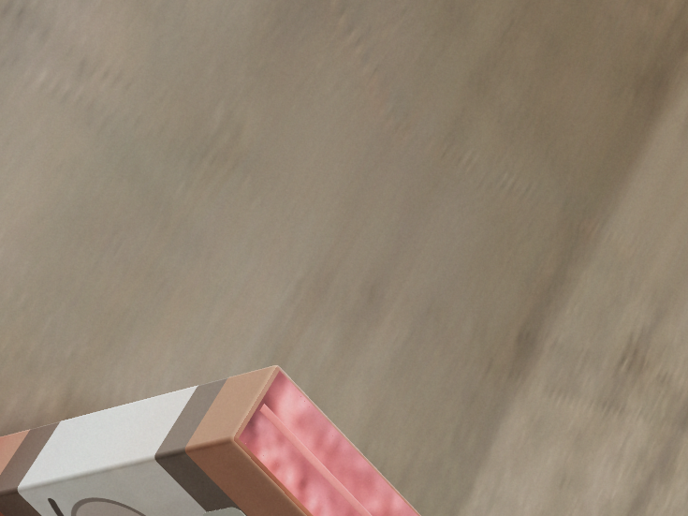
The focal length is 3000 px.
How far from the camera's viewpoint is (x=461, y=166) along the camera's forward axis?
59.2cm

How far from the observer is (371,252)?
1.877 feet

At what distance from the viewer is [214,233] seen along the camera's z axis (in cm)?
54.7

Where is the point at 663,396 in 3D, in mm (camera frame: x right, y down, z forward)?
(66, 29, 618)

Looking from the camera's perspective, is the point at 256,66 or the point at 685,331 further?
the point at 685,331

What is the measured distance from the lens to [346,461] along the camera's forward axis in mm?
455

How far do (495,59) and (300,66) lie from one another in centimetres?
5.3

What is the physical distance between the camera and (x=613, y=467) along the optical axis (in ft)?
1.983

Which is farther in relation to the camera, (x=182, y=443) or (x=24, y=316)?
(x=24, y=316)

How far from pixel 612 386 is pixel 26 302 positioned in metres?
0.144

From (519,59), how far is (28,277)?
0.135 meters

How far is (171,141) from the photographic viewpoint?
1.788ft

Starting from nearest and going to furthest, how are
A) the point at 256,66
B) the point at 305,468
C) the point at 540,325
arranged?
1. the point at 305,468
2. the point at 256,66
3. the point at 540,325

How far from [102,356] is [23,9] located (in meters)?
0.063

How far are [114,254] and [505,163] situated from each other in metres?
0.102

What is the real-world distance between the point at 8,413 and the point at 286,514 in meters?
0.078

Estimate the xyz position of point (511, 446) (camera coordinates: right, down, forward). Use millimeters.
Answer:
(33, 37, 587)

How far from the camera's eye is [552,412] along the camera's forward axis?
1.955ft

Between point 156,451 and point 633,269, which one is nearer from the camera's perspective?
point 156,451

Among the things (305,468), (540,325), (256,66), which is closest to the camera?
(305,468)

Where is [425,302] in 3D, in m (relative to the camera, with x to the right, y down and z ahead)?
(0.016, 0.008, 0.579)

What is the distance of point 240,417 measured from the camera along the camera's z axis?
445 mm

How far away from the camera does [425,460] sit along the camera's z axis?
0.571m
